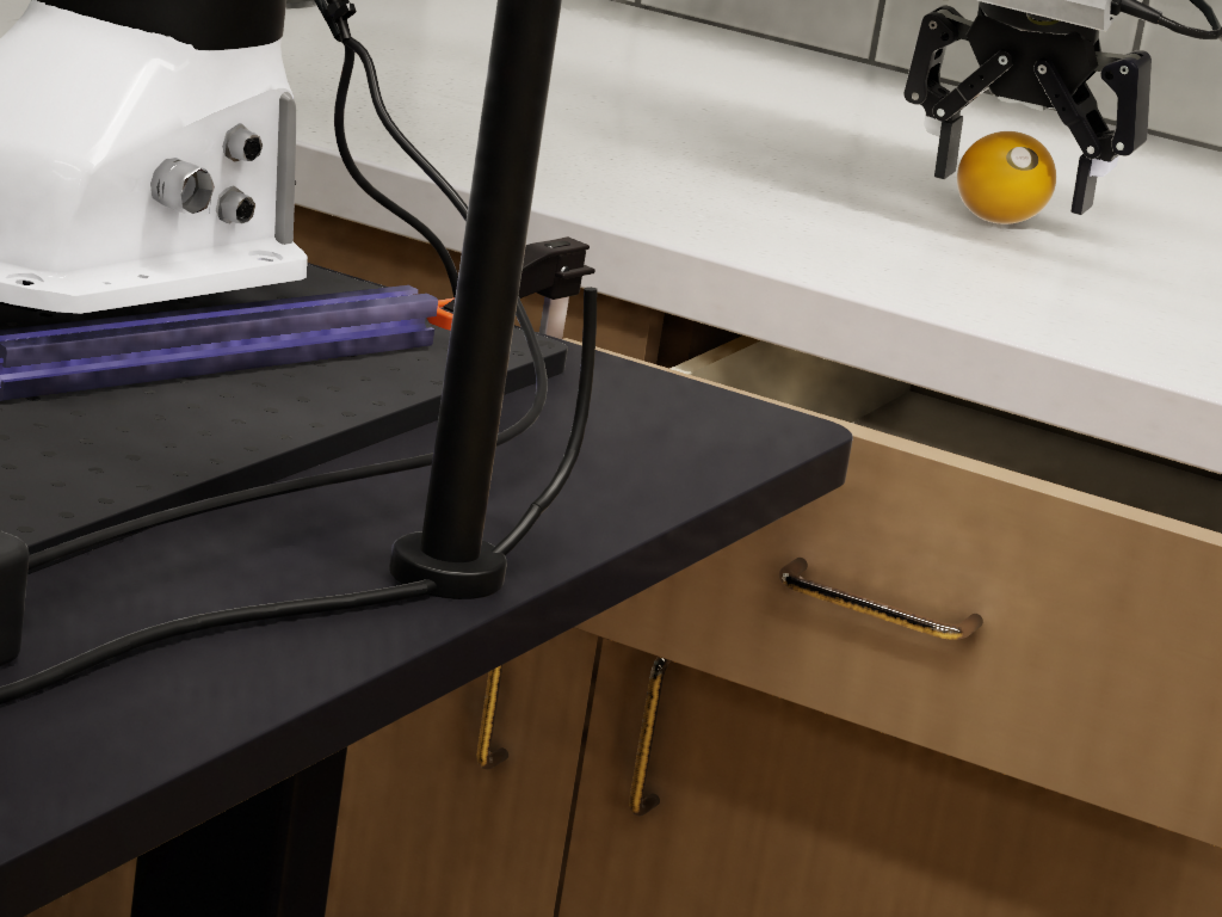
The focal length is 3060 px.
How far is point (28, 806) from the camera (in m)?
1.016
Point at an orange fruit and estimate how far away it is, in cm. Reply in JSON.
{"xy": [1001, 176], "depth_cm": 187.5}
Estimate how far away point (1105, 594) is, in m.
1.554
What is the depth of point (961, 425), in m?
2.052
